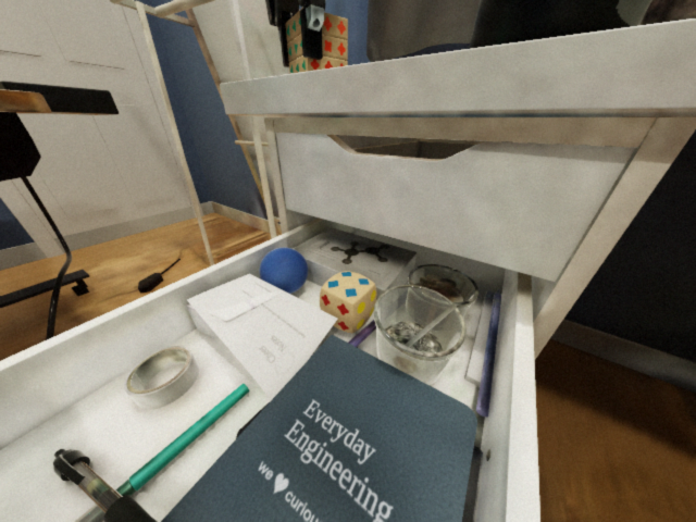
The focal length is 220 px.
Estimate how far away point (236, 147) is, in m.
1.52
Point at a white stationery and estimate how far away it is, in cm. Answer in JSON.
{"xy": [294, 325], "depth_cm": 23.6}
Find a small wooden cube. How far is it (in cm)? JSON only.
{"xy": [351, 306], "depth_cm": 23.0}
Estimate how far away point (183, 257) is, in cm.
137.9
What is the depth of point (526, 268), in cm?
19.7
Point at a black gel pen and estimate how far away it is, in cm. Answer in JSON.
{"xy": [77, 470], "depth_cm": 14.4}
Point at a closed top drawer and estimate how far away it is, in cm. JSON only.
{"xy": [401, 184], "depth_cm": 22.7}
